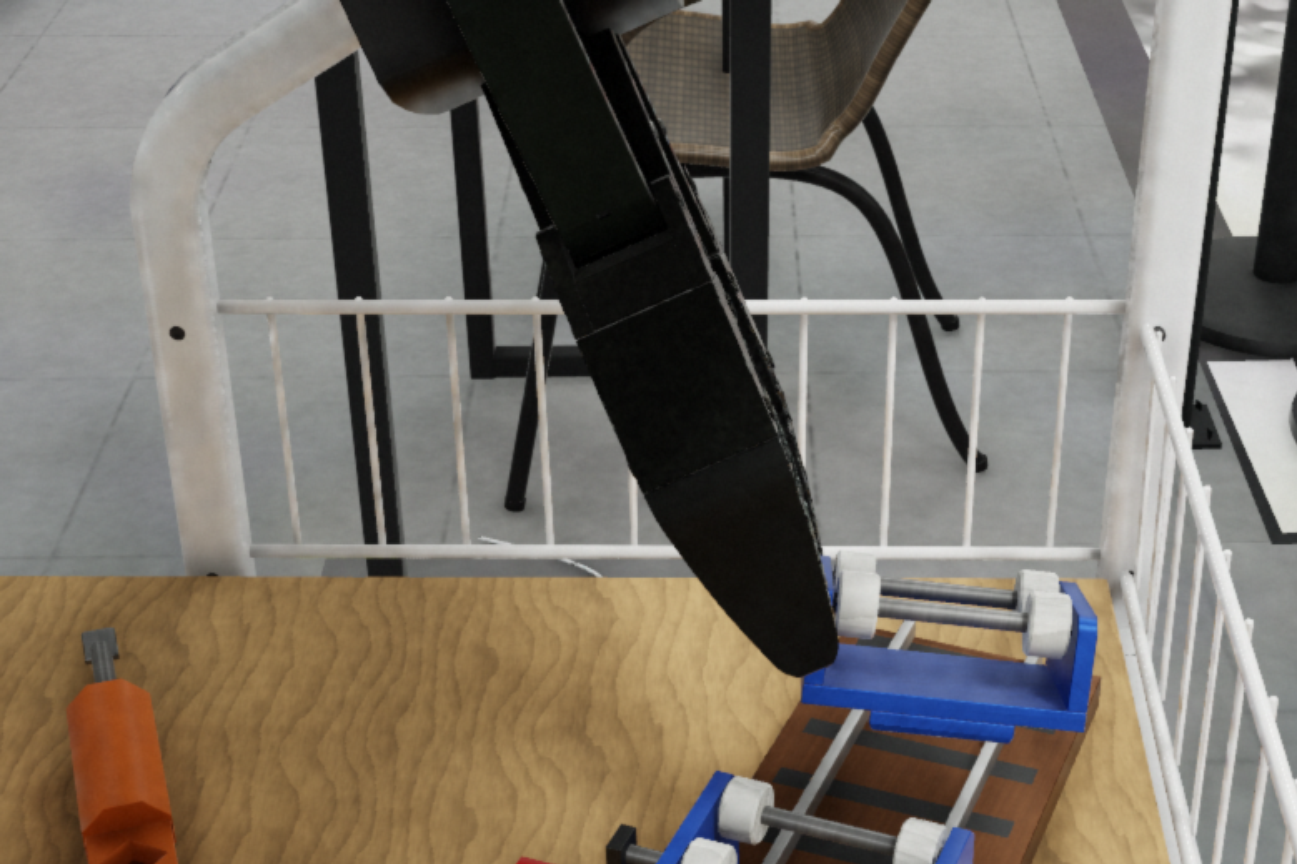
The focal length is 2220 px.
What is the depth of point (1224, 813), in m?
0.48
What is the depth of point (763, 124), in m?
1.65
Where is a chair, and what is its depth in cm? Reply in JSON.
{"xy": [831, 89], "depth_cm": 238.3}
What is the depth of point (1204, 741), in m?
0.50
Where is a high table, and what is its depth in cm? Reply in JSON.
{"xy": [748, 153], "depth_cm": 165.8}
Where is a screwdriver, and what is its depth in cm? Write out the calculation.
Location: (137, 818)
Opposite edges: (75, 779), (162, 764)
Size in the image = √((162 − 75)² + (779 − 764)²) = 88 px
Real size ≈ 1.9 cm
Distance from the camera = focal length × real size / size in the image = 2220 × 1.9 / 88 = 47.9 cm
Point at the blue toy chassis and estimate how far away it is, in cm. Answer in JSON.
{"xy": [1053, 615], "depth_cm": 43.3}
